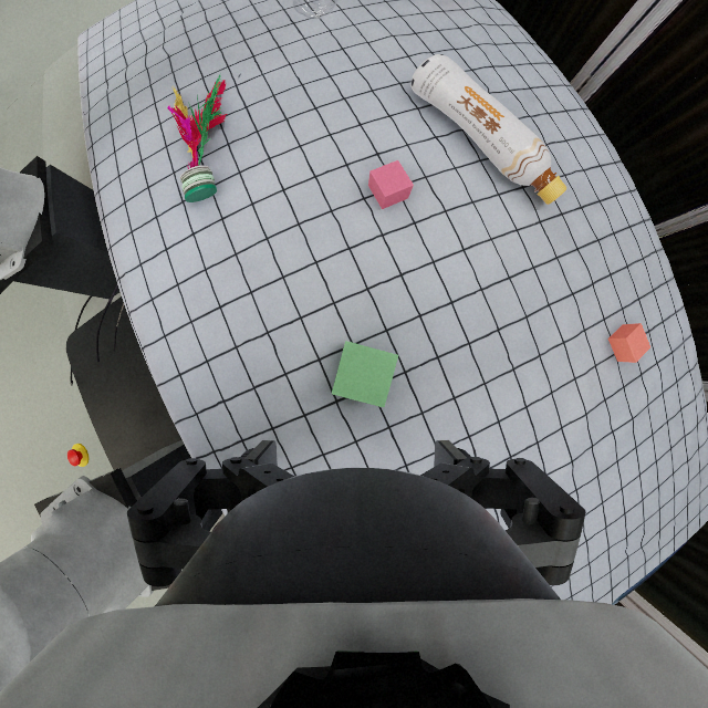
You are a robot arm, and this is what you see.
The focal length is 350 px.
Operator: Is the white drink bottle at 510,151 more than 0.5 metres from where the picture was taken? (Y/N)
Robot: N
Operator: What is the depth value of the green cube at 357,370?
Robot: 0.315 metres
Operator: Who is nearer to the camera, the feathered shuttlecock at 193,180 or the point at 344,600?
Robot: the point at 344,600
